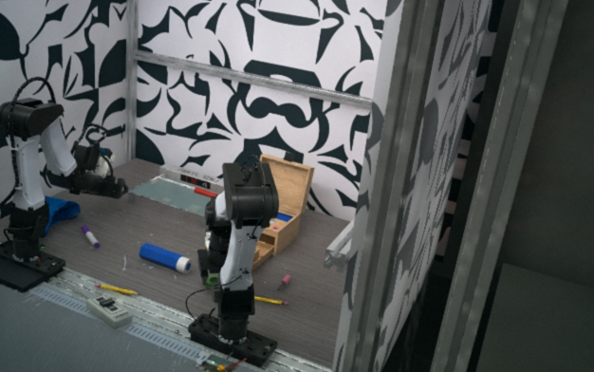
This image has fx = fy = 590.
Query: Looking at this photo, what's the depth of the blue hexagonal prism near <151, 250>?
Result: 5.3 feet.
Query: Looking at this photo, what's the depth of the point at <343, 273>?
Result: 5.5 feet.
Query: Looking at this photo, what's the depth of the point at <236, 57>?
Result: 6.6 feet.
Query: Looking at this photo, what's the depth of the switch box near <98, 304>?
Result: 4.5 feet.
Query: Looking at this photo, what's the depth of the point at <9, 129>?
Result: 4.5 feet.
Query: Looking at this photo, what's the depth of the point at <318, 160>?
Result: 6.6 feet.
